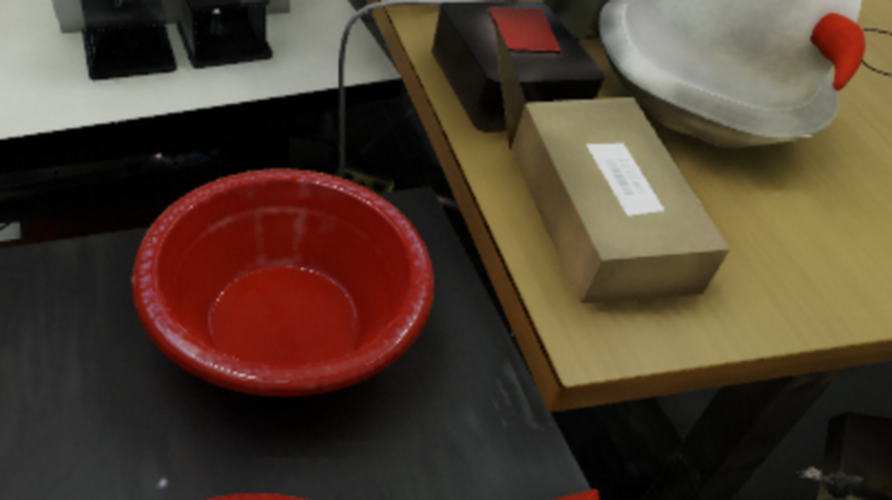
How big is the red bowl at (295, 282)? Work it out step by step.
True size ≈ 17.3 cm
Edge pixels: (132, 283), (433, 283)
Size in the image = 433 − 132 = 301 px
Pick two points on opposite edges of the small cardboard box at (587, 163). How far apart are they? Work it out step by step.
True size ≈ 10.0 cm
Edge pixels: (532, 198), (650, 124)
Size in the image = √((650 − 532)² + (198 − 124)²) = 139 px
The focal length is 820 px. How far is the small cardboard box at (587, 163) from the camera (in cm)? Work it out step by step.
Depth = focal length × true size / size in the image = 820 × 10.0 / 139 = 59.0 cm
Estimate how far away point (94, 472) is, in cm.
43.8
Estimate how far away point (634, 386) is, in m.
0.485
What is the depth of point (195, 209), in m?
0.514
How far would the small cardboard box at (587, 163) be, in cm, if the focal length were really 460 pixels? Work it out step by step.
Depth = focal length × true size / size in the image = 460 × 10.0 / 139 = 33.1 cm
